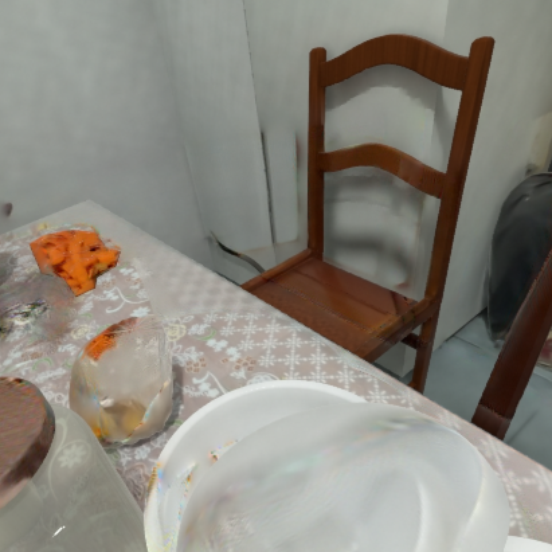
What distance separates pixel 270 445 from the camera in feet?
0.888

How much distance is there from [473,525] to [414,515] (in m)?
0.030

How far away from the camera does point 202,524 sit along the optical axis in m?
0.223

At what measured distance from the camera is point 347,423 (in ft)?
0.876

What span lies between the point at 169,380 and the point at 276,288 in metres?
0.806

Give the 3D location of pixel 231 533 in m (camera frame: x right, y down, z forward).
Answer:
(-0.024, 0.142, 0.203)

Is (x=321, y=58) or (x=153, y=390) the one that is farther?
(x=321, y=58)

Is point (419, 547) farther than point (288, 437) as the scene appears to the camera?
No

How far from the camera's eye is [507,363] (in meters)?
0.536

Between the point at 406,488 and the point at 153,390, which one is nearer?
the point at 406,488

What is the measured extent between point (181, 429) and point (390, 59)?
93.6 centimetres

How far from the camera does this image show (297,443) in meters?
0.259

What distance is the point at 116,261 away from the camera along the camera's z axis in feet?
2.646

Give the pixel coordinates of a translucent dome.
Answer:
(285, 535)

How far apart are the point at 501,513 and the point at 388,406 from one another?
96mm

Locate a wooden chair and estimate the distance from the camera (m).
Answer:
[336, 294], 1.153 m

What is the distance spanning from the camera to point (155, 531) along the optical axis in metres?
0.270

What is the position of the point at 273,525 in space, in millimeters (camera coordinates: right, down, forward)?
(-2, 131, 196)

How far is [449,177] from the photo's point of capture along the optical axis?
0.946 meters
